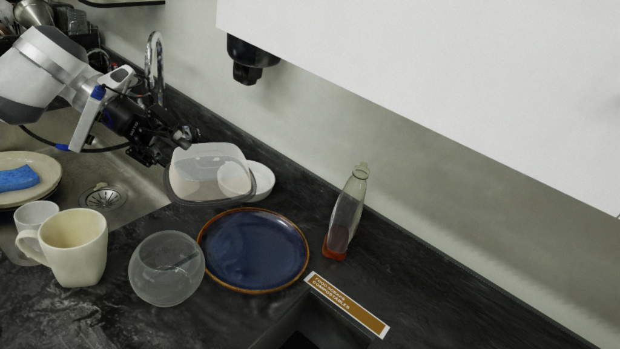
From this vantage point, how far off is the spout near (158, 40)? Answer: 87.3 cm.
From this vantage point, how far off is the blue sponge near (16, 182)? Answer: 92.1 cm.
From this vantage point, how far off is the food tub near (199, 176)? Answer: 69.3 cm.
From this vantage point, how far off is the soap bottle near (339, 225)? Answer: 72.6 cm.
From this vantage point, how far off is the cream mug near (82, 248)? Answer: 56.1 cm.
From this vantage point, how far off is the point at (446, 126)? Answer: 30.6 cm.
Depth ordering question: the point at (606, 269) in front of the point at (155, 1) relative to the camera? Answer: Yes.
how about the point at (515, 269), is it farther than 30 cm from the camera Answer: Yes.
